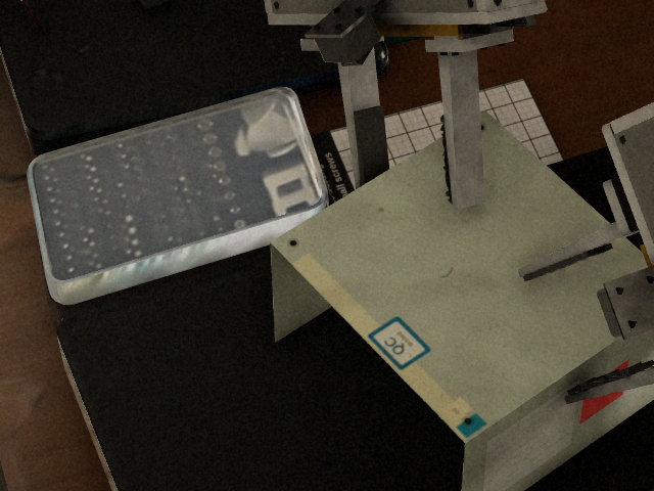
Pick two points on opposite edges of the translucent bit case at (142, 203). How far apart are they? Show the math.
Physical size ≈ 16.7 cm
Edges: (37, 235), (315, 151)
Apparent size = √((315 - 37)² + (235 - 151)²) = 290 px
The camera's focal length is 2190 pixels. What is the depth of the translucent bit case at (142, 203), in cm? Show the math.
Depth = focal length × physical size / apparent size = 2190 × 16.7 / 290 = 126.1 cm
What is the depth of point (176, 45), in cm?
135.7
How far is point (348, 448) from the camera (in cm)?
115.8
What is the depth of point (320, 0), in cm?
113.9
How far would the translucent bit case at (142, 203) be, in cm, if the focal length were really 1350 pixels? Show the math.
Depth = focal length × physical size / apparent size = 1350 × 16.7 / 290 = 77.7 cm
